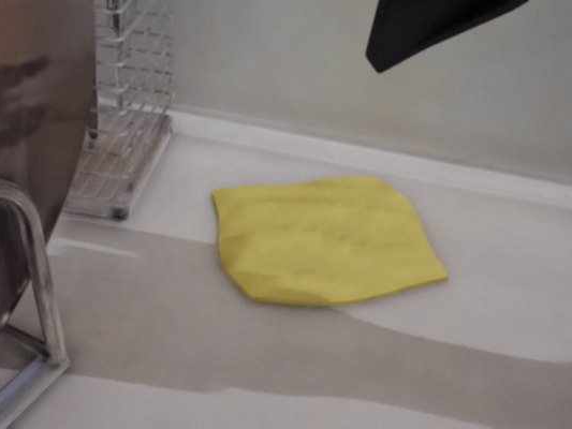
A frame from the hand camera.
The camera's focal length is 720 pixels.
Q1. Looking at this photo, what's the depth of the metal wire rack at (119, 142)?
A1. 24.8 inches

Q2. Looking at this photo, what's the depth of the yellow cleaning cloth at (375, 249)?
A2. 21.3 inches

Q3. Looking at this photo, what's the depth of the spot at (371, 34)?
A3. 13.3 inches

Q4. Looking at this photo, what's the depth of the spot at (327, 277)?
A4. 20.4 inches

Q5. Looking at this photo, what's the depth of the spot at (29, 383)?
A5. 16.5 inches

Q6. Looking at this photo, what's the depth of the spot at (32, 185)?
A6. 15.4 inches

